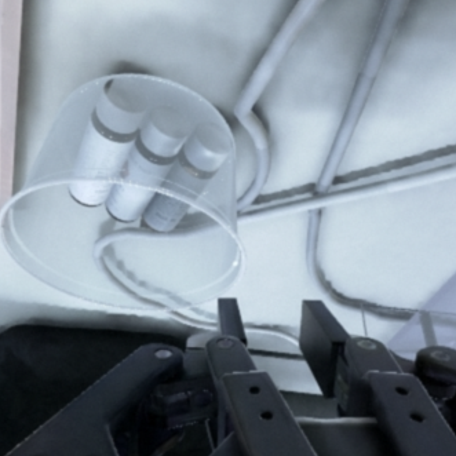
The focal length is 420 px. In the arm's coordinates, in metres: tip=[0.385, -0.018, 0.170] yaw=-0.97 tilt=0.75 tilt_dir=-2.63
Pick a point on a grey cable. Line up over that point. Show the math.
Grey cable: at (375, 58)
Going straight down, the gripper lands at: (267, 150)
Gap right in the image ~ 0.035 m
Gap up in the image ~ 0.055 m
Image right, in the arm's axes = (cos(yaw), sin(yaw)) = (cos(-0.97), sin(-0.97)) = (0.565, -0.825)
Image up, in the arm's axes = (-sin(yaw), cos(yaw)) = (0.825, 0.565)
Move = gap right * image right + gap up * image up = 0.035 * (0.565, -0.825) + 0.055 * (0.825, 0.565) = (0.065, 0.002) m
Goal = tip + move = (0.385, -0.018) + (0.065, 0.002) = (0.450, -0.016) m
Length of the move = sqrt(0.065**2 + 0.002**2) = 0.065 m
Already lined up (within 0.02 m)? 0.065 >= 0.02, so no
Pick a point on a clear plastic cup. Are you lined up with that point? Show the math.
Clear plastic cup: at (39, 230)
Going straight down, the gripper lands at: (267, 150)
Gap right in the image ~ -0.117 m
Gap up in the image ~ -0.024 m
Image right, in the arm's axes = (cos(yaw), sin(yaw)) = (cos(-0.97), sin(-0.97)) = (0.565, -0.825)
Image up, in the arm's axes = (-sin(yaw), cos(yaw)) = (0.825, 0.565)
Move = gap right * image right + gap up * image up = -0.117 * (0.565, -0.825) + (-0.024) * (0.825, 0.565) = (-0.086, 0.083) m
Goal = tip + move = (0.385, -0.018) + (-0.086, 0.083) = (0.299, 0.065) m
Length of the move = sqrt((-0.086)**2 + 0.083**2) = 0.120 m
Lined up (within 0.02 m)? 0.120 >= 0.02, so no
